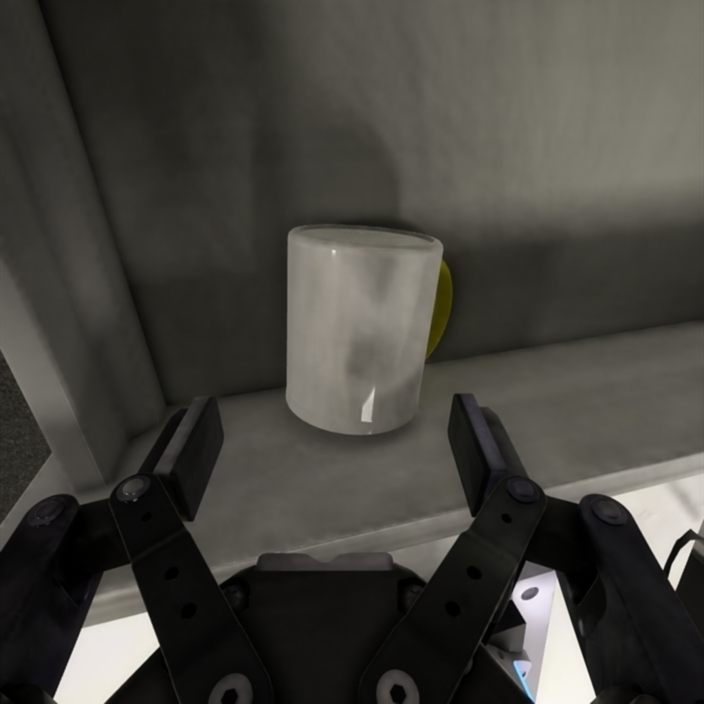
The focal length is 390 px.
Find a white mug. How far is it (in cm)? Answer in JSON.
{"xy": [337, 282], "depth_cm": 17.4}
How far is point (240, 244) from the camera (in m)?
0.229
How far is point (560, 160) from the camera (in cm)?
25.1
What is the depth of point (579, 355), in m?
0.294
